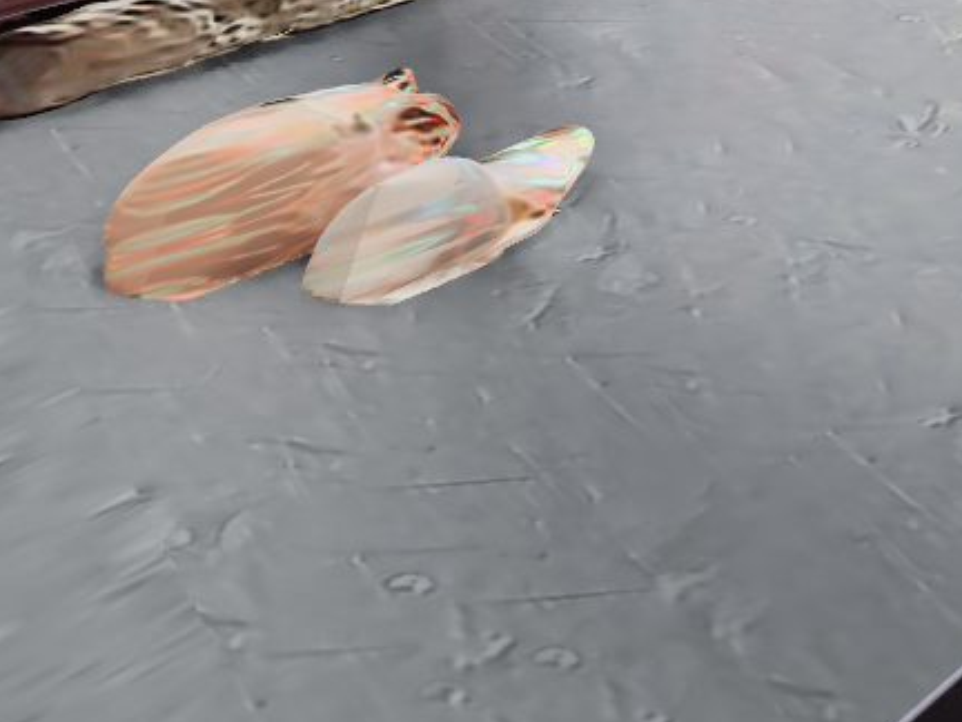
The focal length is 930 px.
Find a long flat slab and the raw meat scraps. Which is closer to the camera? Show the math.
Long flat slab: pixel (56, 65), depth ≈ 47.2 cm
Raw meat scraps: pixel (390, 259), depth ≈ 41.2 cm
Compare the depths: 41.2 < 47.2
Closer to the camera: raw meat scraps
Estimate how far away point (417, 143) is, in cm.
42.9
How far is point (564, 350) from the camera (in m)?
0.405
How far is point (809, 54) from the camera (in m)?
0.562
